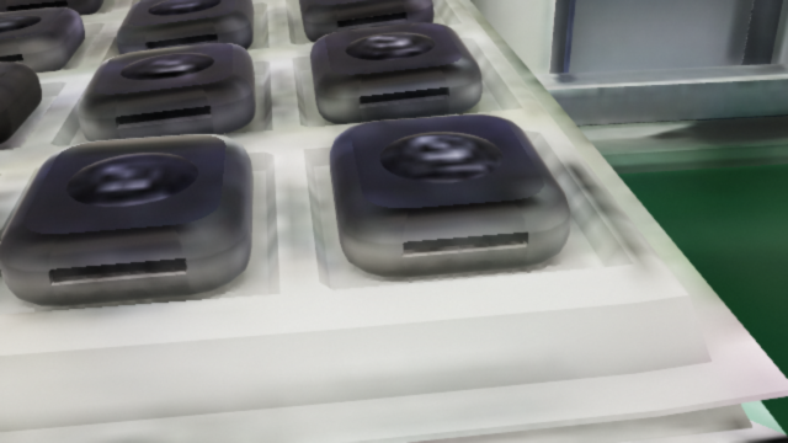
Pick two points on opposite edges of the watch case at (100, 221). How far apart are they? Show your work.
Physical size ≈ 4.0 cm
Opposite edges: (6, 228), (252, 211)
Size in the image = √((252 - 6)² + (228 - 211)²) = 247 px
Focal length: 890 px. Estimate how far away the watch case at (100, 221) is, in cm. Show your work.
Depth = focal length · physical size / size in the image = 890 · 4.0 / 247 = 14.4 cm
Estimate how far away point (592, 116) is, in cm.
49.4
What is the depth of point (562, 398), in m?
0.14
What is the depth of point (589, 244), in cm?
16.1
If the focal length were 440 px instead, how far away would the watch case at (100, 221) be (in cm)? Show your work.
Depth = focal length · physical size / size in the image = 440 · 4.0 / 247 = 7.1 cm
